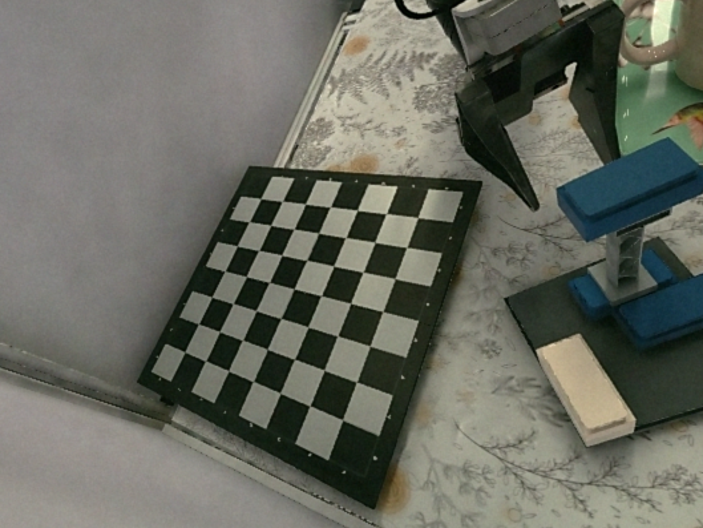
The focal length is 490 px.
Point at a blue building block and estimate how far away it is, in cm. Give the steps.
Pixel: (596, 212)
Edges: (619, 158), (644, 218)
Apparent span = sqrt((644 - 619)^2 + (218 - 158)^2) = 65 px
Physical span ≈ 3.7 cm
Depth = focal length * physical span / apparent span = 490 * 3.7 / 65 = 27.9 cm
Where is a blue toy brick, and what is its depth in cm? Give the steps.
Pixel: (659, 326)
Edges: (657, 290), (675, 337)
Apparent span = sqrt((675 - 657)^2 + (337 - 290)^2) = 50 px
Physical span ≈ 3.5 cm
Depth = focal length * physical span / apparent span = 490 * 3.5 / 50 = 34.3 cm
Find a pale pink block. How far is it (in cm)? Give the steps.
Pixel: (576, 378)
Edges: (563, 400), (607, 375)
Apparent span = sqrt((607 - 563)^2 + (400 - 375)^2) = 51 px
Physical span ≈ 3.3 cm
Depth = focal length * physical span / apparent span = 490 * 3.3 / 51 = 31.7 cm
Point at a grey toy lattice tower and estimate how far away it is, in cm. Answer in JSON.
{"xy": [627, 267], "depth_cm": 34.4}
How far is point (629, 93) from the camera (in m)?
0.473
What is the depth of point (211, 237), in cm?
64.3
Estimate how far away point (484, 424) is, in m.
0.398
